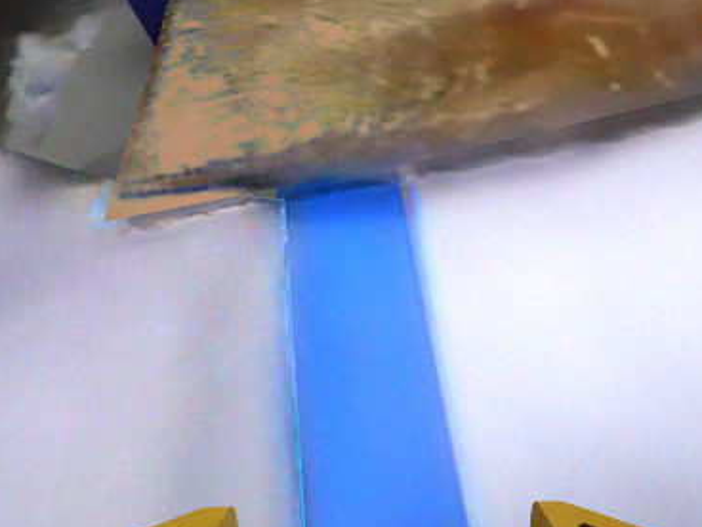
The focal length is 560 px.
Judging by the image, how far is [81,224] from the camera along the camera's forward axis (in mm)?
298

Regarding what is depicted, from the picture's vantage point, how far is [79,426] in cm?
26.0

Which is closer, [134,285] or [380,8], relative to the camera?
[134,285]

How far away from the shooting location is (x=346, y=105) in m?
0.284

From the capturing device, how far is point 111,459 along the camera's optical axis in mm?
244

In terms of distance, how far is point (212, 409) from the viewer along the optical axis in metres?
0.234

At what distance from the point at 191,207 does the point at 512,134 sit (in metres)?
0.159

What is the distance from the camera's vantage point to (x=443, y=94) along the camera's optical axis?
0.903 ft

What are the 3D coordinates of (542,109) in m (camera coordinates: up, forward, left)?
(0.073, 0.259, -0.091)

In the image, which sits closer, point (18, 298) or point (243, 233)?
point (243, 233)

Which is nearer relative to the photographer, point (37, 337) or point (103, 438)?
point (103, 438)

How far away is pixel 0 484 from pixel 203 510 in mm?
234

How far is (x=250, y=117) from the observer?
11.64 inches

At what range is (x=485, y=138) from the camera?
25.9 cm

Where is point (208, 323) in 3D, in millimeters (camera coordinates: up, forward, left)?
(-26, 254, 62)

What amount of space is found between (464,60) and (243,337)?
0.576 feet

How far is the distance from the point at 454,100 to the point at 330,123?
62mm
